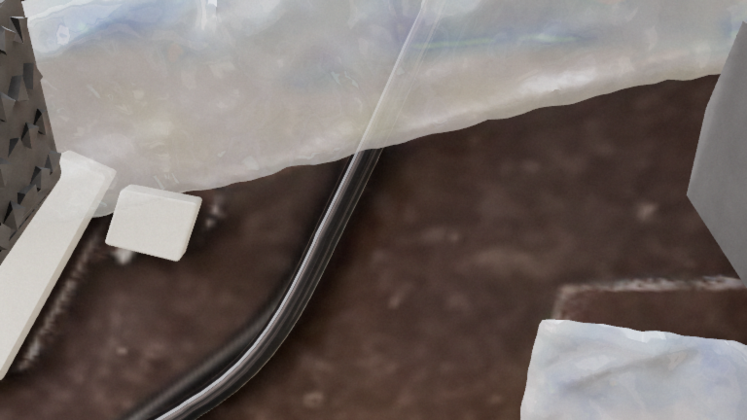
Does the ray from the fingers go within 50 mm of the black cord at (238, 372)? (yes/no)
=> No.
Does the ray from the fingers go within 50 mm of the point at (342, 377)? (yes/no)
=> No.
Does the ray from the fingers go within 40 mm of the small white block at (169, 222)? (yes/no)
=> No.
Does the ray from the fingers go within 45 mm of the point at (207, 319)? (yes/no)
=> No.
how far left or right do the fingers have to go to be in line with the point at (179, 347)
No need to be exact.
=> Probably 5 cm left.
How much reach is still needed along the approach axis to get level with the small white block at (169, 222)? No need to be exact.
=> 6 cm from the fingertips.
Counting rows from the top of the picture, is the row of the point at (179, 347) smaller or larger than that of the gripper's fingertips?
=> The row number is larger for the point at (179, 347).
